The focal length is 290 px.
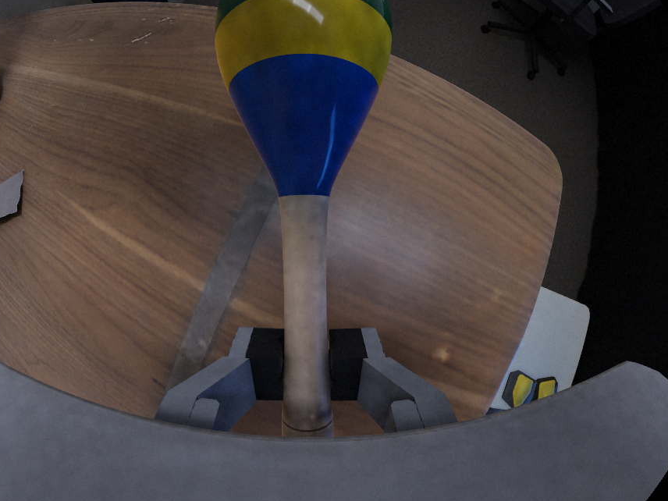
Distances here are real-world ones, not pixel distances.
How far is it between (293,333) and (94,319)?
19.3 centimetres

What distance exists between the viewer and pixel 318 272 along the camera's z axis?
2.97 inches

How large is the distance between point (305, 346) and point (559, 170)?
0.26 meters

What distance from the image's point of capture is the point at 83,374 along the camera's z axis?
0.522 ft

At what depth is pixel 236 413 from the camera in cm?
7.0

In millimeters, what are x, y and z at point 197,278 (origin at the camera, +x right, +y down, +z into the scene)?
(-88, 19, 173)

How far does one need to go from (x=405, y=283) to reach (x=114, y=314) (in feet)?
0.68

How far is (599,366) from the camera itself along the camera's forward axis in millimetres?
822

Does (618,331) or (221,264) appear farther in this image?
(618,331)

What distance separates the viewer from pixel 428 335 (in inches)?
7.17

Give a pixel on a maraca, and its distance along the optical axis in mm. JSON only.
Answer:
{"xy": [289, 23], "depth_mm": 51}

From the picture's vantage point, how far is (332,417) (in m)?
0.08

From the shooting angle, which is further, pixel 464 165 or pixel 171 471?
pixel 464 165

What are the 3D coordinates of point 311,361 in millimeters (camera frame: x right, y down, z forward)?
(-6, 30, 76)

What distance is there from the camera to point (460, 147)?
0.630ft

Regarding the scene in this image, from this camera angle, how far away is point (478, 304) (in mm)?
186

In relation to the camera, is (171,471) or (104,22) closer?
(171,471)

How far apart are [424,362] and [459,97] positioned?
199mm
